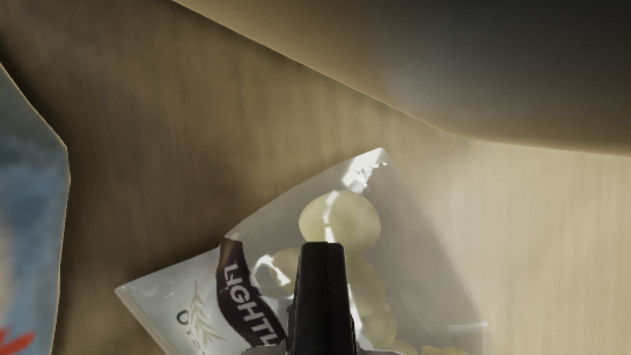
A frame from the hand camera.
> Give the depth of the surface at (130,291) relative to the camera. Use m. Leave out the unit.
0.095
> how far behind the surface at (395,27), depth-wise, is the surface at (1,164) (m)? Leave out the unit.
0.042
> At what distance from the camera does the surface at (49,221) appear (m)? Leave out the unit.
0.082
